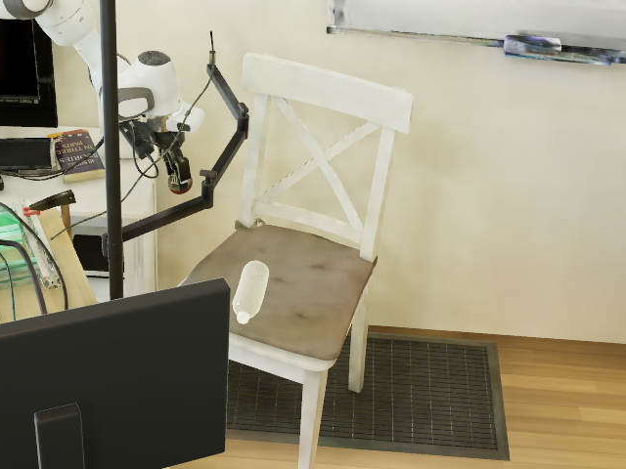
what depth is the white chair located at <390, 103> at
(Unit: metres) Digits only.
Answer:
2.80
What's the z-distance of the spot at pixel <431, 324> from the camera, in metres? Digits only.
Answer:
3.53
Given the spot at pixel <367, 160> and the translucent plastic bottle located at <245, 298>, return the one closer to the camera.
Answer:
translucent plastic bottle located at <245, 298>
